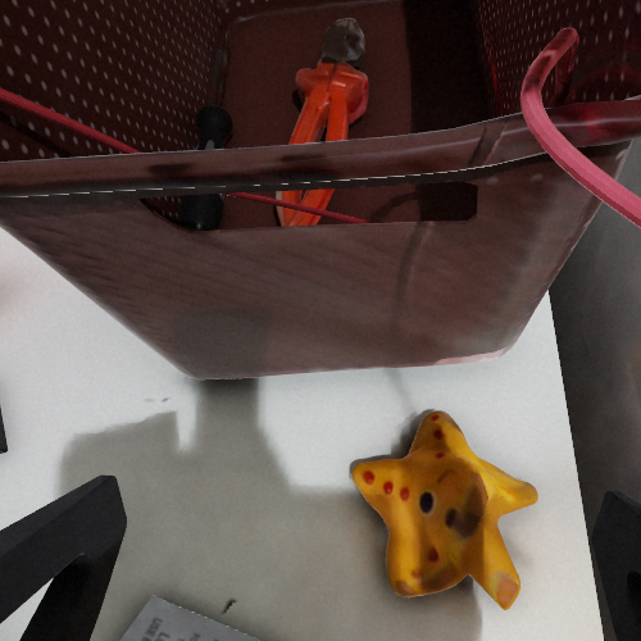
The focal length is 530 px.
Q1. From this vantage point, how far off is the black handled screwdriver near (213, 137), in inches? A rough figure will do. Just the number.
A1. 11

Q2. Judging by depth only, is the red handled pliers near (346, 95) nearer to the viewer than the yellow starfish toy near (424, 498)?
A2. No

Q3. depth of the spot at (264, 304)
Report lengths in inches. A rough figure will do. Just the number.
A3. 7

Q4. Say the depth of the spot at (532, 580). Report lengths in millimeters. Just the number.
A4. 193

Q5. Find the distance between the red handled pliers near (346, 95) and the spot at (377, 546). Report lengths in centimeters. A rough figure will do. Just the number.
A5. 22

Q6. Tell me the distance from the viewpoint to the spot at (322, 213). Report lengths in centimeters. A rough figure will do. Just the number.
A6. 21

